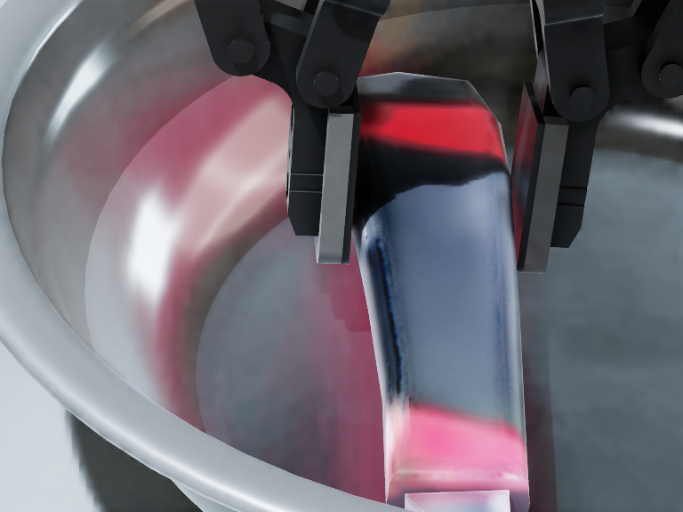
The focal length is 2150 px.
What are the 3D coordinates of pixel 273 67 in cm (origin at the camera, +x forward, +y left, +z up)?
(44.4, 1.4, 3.9)

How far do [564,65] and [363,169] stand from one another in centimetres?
5.6

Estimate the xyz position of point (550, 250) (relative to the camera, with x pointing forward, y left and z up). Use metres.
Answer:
(0.504, -0.049, 0.001)

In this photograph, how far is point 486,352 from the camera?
0.429 metres

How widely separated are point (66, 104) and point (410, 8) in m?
0.107

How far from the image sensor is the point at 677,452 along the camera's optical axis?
44.9 centimetres

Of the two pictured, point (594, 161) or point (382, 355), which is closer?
point (382, 355)

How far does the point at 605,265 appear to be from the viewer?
49.9cm

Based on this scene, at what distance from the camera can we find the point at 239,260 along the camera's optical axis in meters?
0.500

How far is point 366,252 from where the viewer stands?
456 mm

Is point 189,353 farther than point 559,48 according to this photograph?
Yes

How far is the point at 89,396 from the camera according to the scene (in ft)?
1.187

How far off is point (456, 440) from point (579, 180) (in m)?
0.078

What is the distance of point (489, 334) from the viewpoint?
433 millimetres

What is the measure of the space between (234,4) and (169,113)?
6.8 cm

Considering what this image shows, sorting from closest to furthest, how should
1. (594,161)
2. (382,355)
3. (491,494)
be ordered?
(491,494) → (382,355) → (594,161)

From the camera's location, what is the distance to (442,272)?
44.7cm

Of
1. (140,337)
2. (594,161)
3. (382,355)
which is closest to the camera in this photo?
(382,355)

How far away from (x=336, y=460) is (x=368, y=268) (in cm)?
4.1

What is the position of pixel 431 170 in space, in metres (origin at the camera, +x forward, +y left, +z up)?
(0.473, -0.020, 0.019)

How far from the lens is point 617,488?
0.441 meters

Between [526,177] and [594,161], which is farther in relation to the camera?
[594,161]

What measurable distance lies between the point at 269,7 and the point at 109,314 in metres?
0.073
